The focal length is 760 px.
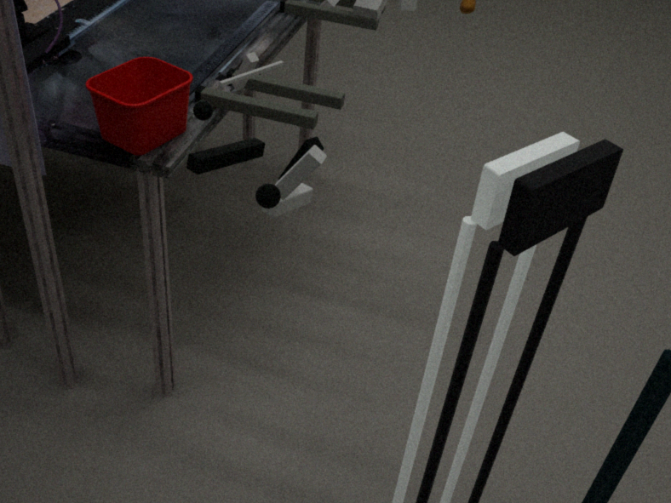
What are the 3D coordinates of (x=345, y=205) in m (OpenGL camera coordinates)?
(0.035, 0.167, -2.752)

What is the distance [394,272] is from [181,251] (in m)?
0.703

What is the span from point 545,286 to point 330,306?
28.48 inches

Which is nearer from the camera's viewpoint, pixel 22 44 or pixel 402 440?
pixel 22 44

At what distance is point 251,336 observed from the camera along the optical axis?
7.238 feet

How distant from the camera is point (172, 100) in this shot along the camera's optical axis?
150.5 cm

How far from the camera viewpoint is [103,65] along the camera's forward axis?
1.817m

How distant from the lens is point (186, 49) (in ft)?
6.296

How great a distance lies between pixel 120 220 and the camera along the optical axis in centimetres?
256.7

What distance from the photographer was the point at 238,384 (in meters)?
2.064

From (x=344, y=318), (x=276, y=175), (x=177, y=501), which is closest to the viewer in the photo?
(x=177, y=501)

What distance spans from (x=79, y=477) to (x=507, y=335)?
1280 mm

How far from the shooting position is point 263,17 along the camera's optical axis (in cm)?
210.3

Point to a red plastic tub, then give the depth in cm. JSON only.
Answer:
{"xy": [151, 112], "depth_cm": 147.1}

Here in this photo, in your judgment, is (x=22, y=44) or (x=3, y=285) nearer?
(x=22, y=44)

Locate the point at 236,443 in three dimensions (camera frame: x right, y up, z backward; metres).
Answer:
(-0.252, -0.490, -1.913)

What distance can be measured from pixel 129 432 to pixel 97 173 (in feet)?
3.934

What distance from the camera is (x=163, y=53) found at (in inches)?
74.52
